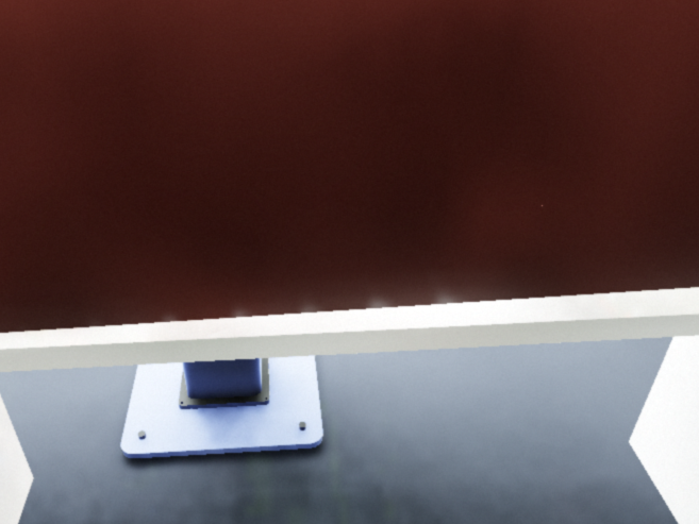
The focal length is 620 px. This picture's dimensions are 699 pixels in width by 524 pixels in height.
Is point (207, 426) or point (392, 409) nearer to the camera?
point (207, 426)

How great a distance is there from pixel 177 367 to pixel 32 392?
337 mm

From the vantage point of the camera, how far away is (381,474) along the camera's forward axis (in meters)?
1.284

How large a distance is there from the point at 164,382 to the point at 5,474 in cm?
38.5

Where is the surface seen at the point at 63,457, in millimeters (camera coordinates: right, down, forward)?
(-598, 410, 1275)

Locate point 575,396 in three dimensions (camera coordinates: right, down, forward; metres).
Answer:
(0.512, 0.309, 1.479)

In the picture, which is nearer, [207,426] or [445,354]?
[207,426]

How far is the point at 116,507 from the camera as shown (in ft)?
3.908

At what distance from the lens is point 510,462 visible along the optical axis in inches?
52.10

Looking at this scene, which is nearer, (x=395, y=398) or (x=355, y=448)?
(x=355, y=448)

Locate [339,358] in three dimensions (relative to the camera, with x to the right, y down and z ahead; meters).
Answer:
(-0.026, 0.239, 1.546)

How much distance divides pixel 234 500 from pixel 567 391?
0.792 metres

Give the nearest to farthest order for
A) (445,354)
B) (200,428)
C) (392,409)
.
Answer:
(200,428) < (392,409) < (445,354)

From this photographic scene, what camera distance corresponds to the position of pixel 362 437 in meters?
1.356

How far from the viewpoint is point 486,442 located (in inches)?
53.62

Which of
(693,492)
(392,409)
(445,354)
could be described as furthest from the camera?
(445,354)

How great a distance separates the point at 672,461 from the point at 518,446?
0.280m

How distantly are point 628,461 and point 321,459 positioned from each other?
0.629 meters

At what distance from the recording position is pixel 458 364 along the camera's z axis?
1549 mm

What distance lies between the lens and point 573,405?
1.458m

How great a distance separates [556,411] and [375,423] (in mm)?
409

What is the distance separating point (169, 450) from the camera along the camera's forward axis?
4.156 feet

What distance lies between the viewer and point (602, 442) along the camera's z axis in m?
1.377
